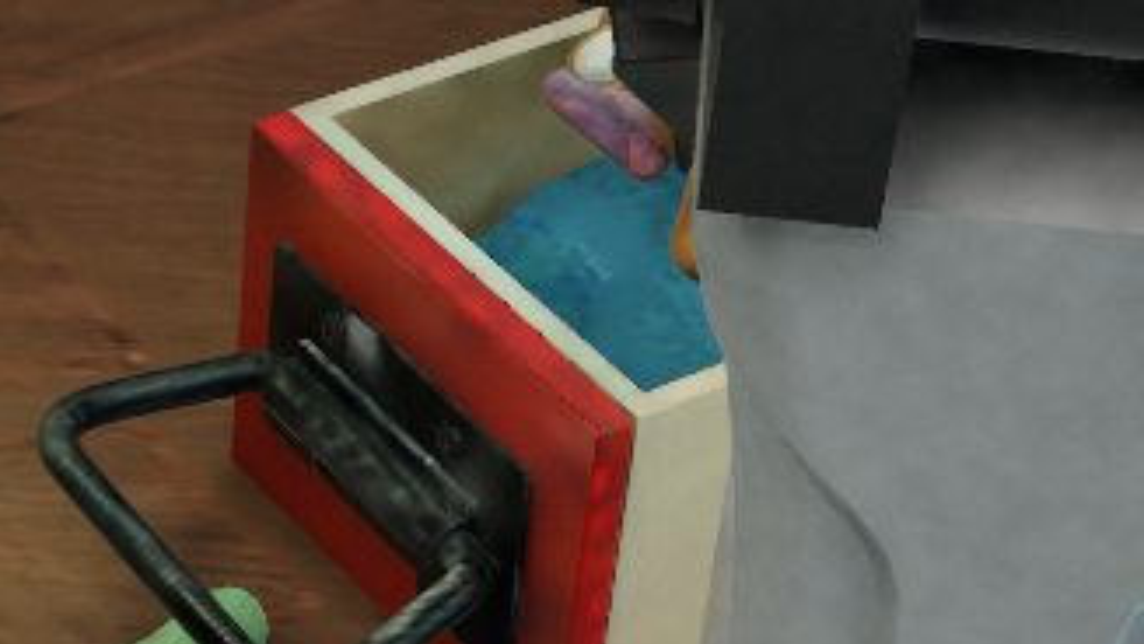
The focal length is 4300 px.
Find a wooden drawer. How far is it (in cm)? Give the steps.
Location: (348, 267)
Endpoints: (115, 550), (629, 378)
Size in the image = √((629 − 115)² + (550 − 378)²) = 542 px
True size ≈ 10.1 cm
Depth = focal length × true size ÷ size in the image = 4300 × 10.1 ÷ 542 = 80.1 cm
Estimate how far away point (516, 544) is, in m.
0.799
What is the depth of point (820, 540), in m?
0.383
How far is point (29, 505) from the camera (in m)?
0.879
